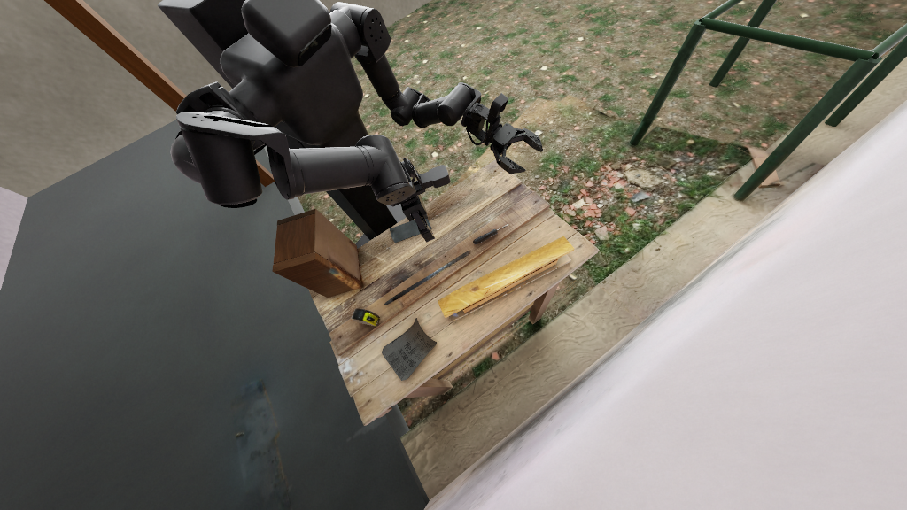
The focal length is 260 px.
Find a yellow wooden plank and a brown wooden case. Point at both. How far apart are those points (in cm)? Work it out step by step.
Yellow wooden plank: pixel (467, 292), depth ≈ 79.0 cm
Brown wooden case: pixel (298, 240), depth ≈ 75.0 cm
Offset across the image ≈ 50.6 cm
Depth offset = 79.0 - 75.0 = 4.0 cm
Straight-line distance = √(offset across the image² + depth offset²) = √(50.6² + 4.0²) = 50.8 cm
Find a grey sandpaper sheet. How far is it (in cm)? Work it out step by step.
Position in the image: (405, 349)
Opposite edges: (391, 366), (426, 334)
Apparent span = √((426 - 391)² + (366 - 334)²) = 47 px
Physical span ≈ 13.7 cm
Distance = focal length × physical span / apparent span = 260 × 13.7 / 47 = 75.8 cm
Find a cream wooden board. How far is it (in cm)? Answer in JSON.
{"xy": [461, 314], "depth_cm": 80.9}
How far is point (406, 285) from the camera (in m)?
0.879
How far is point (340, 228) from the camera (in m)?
2.325
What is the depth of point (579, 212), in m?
1.920
